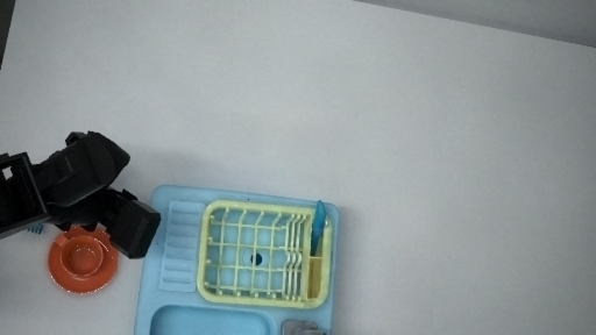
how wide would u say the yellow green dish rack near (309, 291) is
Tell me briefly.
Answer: The true width of the yellow green dish rack near (309, 291) is 184mm.
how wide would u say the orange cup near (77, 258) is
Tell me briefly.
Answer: The true width of the orange cup near (77, 258) is 59mm.
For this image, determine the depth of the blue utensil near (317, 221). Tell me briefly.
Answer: Relative to the camera, the blue utensil near (317, 221) sits at a depth of 1106mm.
